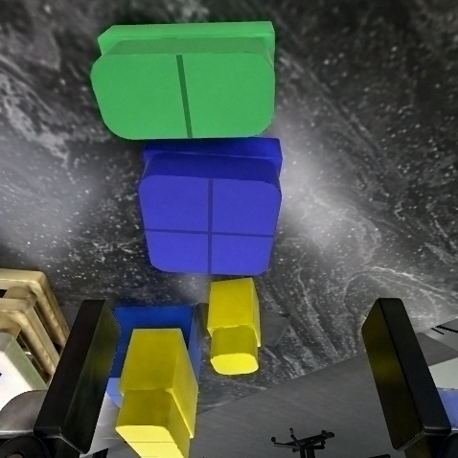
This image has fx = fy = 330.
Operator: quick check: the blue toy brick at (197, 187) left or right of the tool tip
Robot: It's left for the blue toy brick at (197, 187).
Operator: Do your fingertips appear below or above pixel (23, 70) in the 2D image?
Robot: In the 2D image, the fingertips are below pixel (23, 70).
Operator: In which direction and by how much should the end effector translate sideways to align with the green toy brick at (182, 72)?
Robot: Estimate: 0.019 m to the left.
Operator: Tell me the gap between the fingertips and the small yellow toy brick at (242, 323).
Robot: 0.096 m.
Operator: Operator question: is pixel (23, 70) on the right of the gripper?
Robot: No.
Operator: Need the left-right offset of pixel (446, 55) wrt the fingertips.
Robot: 0.084 m to the right or so.
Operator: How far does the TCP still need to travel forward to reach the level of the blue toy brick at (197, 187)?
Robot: Approximately 0.037 m.
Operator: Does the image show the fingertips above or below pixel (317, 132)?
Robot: The fingertips appear below pixel (317, 132) in the image.
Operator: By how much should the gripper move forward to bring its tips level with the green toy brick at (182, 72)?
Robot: Roughly 0.038 m ahead of the tips.
